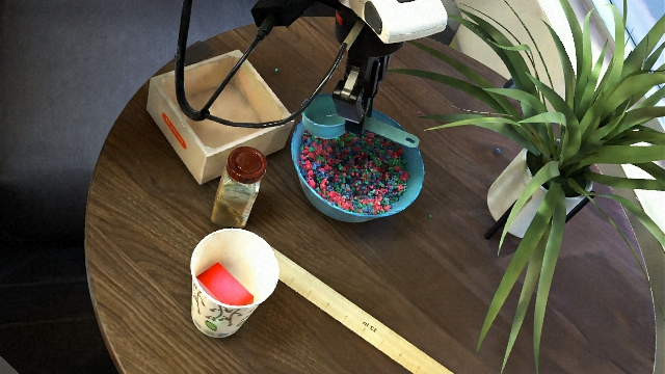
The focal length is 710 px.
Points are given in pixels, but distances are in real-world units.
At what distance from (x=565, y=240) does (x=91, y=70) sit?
122.0 centimetres

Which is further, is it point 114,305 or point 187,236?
point 187,236

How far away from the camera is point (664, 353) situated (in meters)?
1.332

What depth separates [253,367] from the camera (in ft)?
2.538

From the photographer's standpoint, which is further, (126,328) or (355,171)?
(355,171)

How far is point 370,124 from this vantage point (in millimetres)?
832

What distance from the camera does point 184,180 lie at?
87.9 cm

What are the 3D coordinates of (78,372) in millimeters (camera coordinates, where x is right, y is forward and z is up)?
(-614, 1726, -448)

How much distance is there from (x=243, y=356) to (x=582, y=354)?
0.435m

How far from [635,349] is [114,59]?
4.456 feet

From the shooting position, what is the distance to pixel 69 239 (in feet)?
6.043

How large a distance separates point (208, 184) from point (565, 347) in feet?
1.625

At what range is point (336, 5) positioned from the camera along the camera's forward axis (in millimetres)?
696

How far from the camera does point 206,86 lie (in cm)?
95.3

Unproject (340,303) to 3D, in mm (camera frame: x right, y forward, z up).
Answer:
(9, 842, -138)

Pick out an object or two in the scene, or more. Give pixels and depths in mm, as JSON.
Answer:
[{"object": "blue bowl", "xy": [416, 165], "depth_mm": 923}, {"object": "yellow wooden ruler", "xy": [288, 273], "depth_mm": 844}, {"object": "potted green plant", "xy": [587, 135], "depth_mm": 831}, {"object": "paper cup", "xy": [262, 275], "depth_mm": 754}, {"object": "colorful gravel", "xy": [356, 144], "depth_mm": 932}, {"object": "glass spice jar", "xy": [239, 198], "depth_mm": 813}]

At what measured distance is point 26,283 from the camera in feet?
5.944

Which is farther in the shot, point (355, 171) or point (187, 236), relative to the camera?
point (355, 171)
